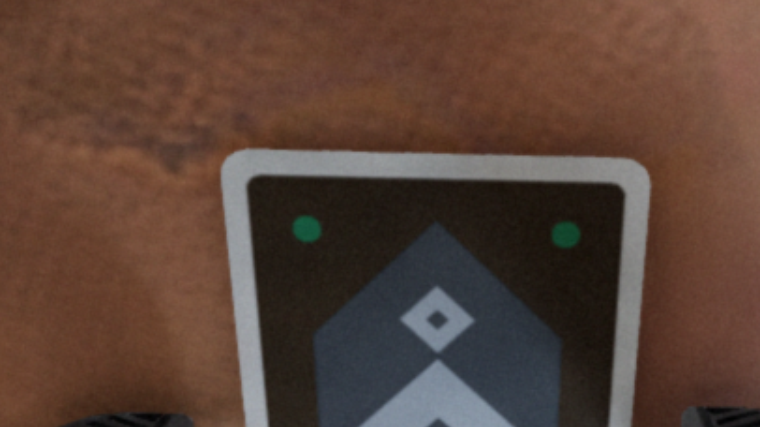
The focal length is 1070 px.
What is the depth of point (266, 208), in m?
0.136
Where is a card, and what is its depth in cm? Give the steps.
Pixel: (364, 285)
Opposite edges: (243, 406), (632, 414)
Span in the image = √((632 - 243)² + (414 - 406)²) = 389 px
Real span ≈ 5.4 cm
Depth = focal length × real span / span in the image = 1070 × 5.4 / 389 = 14.9 cm
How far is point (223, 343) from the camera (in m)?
0.147
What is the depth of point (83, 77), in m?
0.131
